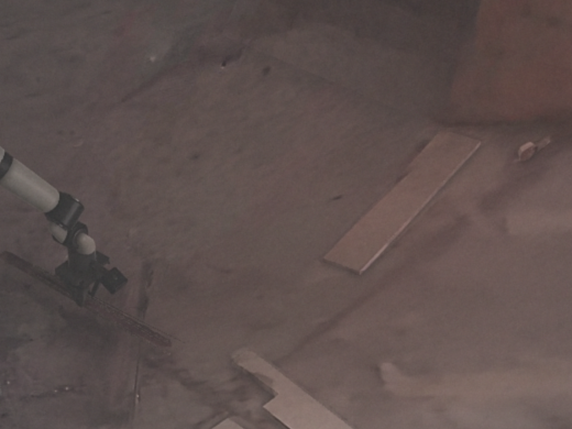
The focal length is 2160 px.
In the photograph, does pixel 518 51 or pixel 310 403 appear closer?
pixel 310 403

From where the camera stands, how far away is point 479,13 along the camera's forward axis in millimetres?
5052

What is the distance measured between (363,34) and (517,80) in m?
0.40

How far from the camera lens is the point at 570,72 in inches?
197.87

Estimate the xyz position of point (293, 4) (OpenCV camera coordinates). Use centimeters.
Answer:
(1.8, -51.3, 529.1)

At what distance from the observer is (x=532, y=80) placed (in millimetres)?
5030

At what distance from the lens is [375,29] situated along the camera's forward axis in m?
5.17

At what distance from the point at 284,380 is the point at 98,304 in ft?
1.40

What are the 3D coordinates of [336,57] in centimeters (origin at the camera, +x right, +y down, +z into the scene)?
(12.1, -37.8, 521.3)

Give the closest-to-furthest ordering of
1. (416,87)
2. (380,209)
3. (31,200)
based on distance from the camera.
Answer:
(31,200) < (380,209) < (416,87)

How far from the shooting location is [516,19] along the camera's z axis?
5.01 meters

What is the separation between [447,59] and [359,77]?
23.0 centimetres

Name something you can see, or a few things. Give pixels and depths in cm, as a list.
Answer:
- long dark grooved strip (88, 304): 445.2 cm

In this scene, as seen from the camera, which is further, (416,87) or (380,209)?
(416,87)

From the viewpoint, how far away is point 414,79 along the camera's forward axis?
510.5cm

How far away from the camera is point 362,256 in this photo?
15.244 ft

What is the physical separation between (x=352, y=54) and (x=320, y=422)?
1.25 meters

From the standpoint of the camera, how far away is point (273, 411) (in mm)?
4250
